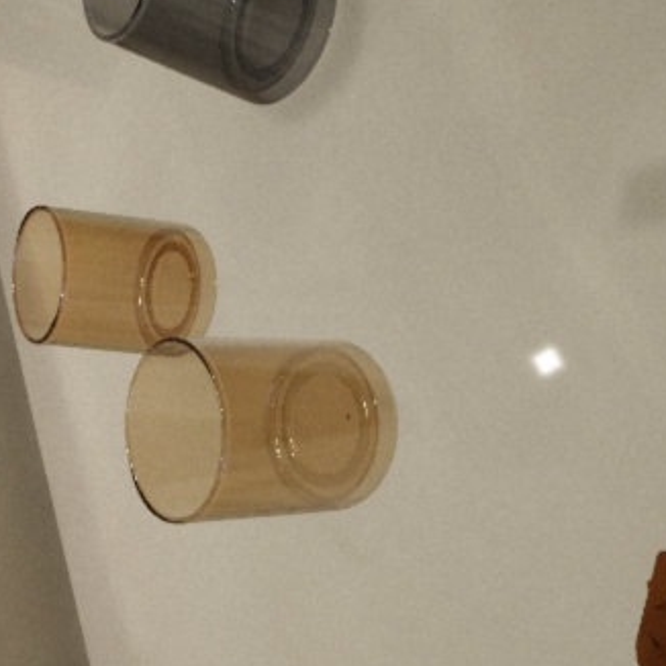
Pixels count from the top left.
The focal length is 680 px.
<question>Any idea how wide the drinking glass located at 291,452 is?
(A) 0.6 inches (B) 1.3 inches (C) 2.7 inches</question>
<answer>C</answer>
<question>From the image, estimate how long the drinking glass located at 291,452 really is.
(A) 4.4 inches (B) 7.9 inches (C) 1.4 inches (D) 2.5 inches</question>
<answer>A</answer>
